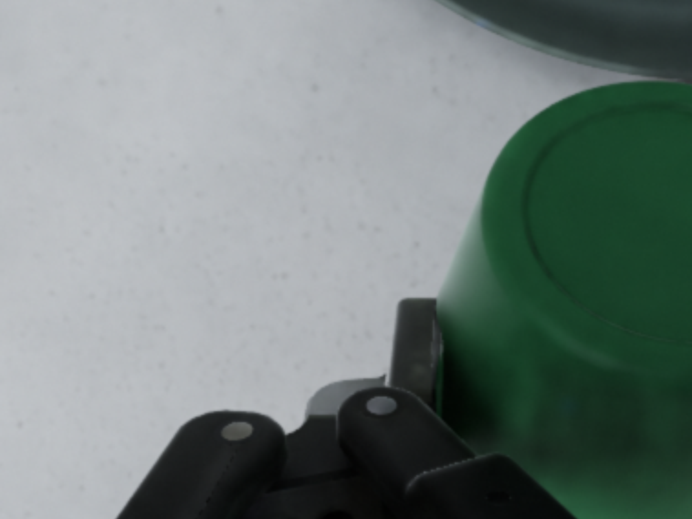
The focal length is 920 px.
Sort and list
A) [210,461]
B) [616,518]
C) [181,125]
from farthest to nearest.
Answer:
[181,125]
[616,518]
[210,461]

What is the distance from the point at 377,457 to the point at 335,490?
10 millimetres

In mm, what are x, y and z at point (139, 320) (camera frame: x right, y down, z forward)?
(-63, 19, 281)

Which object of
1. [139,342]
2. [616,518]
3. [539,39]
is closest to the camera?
[616,518]

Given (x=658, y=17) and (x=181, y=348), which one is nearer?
(x=658, y=17)

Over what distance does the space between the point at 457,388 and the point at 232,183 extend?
14.1 centimetres

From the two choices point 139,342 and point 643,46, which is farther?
point 139,342

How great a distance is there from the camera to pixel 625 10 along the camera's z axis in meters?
0.23

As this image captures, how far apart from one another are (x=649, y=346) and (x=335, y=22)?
0.16 metres

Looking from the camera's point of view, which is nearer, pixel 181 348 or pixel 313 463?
pixel 313 463

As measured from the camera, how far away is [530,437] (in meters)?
0.13

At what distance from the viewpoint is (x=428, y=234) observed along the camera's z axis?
0.870ft

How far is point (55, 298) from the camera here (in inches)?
11.09

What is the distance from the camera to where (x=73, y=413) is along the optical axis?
292 millimetres

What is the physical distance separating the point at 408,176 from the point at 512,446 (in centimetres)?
13.7

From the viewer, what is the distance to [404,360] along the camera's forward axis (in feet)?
0.45

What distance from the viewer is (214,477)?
0.349 ft

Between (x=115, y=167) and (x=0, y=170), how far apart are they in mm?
34

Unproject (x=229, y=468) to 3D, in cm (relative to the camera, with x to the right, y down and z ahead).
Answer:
(-1.4, 2.5, 10.8)

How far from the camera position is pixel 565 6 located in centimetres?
22.7

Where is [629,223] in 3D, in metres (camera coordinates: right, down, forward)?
(0.038, -0.005, 0.123)

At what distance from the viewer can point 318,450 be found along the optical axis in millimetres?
121

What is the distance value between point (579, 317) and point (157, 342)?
19.0 centimetres
